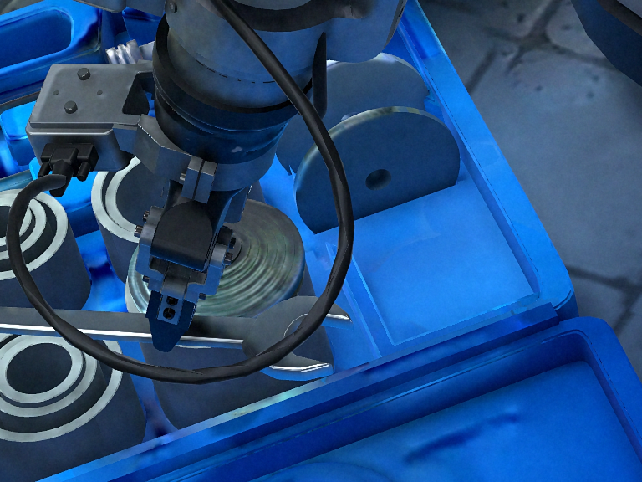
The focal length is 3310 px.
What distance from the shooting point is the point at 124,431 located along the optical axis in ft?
5.263

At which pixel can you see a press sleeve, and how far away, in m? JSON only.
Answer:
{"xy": [28, 374], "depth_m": 1.615}

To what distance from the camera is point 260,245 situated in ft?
5.185

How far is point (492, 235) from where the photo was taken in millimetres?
1675

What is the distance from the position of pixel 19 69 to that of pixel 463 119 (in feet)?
0.829

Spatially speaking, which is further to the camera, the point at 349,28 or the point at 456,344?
the point at 456,344

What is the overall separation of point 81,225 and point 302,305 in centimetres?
25.4

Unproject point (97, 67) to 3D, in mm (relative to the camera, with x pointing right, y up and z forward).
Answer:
(-95, 74, 1414)

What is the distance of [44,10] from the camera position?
1.816m

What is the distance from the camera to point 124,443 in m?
1.607

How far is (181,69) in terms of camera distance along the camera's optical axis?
4.405ft

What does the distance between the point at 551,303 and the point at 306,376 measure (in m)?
0.168

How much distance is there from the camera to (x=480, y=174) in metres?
1.673

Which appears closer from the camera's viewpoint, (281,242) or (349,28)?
(349,28)

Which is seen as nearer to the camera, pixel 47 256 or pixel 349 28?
pixel 349 28

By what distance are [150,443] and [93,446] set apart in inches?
1.15

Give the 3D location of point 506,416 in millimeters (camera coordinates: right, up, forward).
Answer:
(89, -84, 1586)

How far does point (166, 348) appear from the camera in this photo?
1.504m
